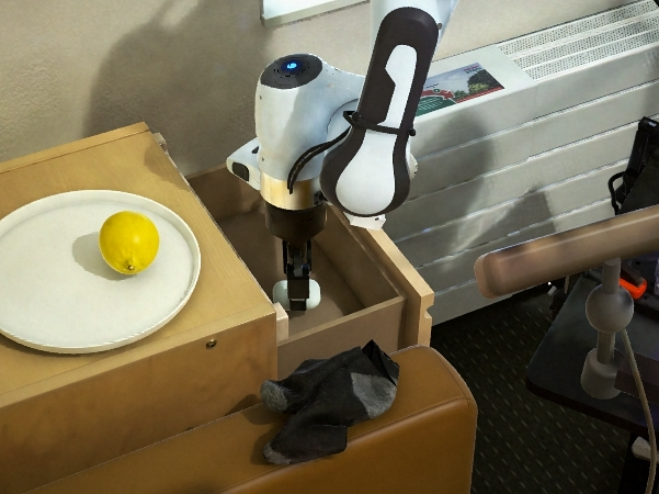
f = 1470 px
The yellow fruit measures 0.2 ft across.
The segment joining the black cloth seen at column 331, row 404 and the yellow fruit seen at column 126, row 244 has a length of 1.0 ft.
